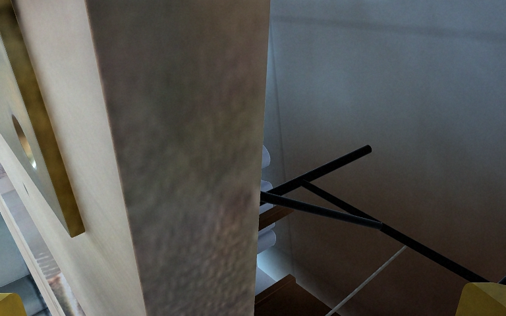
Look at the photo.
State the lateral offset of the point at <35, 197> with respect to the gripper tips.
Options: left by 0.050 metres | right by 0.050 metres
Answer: left by 0.050 metres
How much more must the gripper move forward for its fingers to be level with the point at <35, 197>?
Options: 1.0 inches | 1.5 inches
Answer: 1.0 inches
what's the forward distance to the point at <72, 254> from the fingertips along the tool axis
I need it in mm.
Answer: 5 millimetres
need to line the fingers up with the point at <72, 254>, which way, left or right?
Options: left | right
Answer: left
